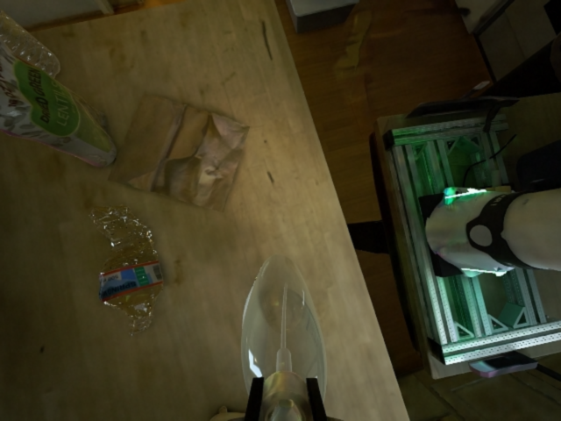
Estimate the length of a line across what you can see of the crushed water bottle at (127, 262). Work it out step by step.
Actual size ~ 18.4 cm
Opposite edges: (120, 205), (136, 332)
Size in the image = sqrt((136 - 120)**2 + (332 - 205)**2) = 128 px
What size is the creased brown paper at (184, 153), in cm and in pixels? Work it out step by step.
Actual size ~ 20.1 cm
Opposite edges: (125, 136), (236, 169)
Size in the image = sqrt((236 - 125)**2 + (169 - 136)**2) = 116 px
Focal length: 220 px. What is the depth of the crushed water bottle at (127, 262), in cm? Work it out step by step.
Distance = focal length * actual size / size in the image = 220 * 18.4 / 128 = 31.6 cm
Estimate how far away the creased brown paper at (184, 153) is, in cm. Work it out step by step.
Distance = focal length * actual size / size in the image = 220 * 20.1 / 116 = 38.1 cm
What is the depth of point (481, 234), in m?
0.344
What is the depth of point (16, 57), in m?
0.247
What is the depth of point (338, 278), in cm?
37.2
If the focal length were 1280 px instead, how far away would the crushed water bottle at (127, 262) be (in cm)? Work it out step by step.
Distance = focal length * actual size / size in the image = 1280 * 18.4 / 128 = 184.0 cm
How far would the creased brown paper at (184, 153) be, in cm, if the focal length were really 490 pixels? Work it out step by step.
Distance = focal length * actual size / size in the image = 490 * 20.1 / 116 = 84.9 cm
